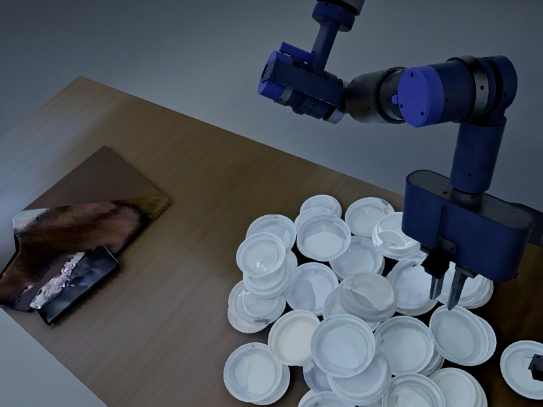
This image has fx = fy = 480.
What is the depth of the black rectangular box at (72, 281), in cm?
97.3
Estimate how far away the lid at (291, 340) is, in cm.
74.1
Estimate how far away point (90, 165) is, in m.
1.152
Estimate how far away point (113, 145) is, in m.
1.197
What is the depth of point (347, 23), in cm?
76.1
